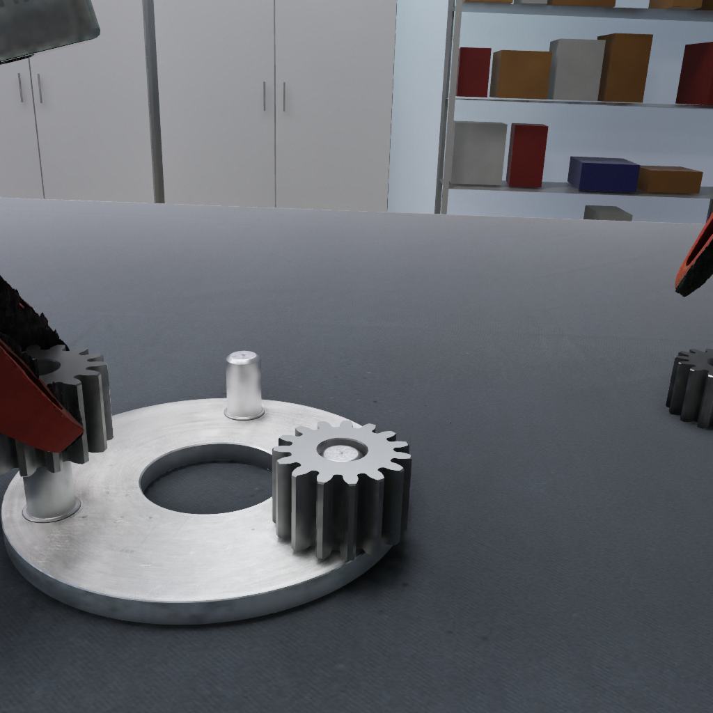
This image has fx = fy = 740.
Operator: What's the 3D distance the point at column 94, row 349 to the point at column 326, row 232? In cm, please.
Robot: around 38.0 centimeters
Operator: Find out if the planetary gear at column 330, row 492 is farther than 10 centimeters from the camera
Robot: yes
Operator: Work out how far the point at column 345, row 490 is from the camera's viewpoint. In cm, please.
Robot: around 20.8 centimeters
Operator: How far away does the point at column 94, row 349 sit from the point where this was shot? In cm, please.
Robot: around 40.1 centimeters
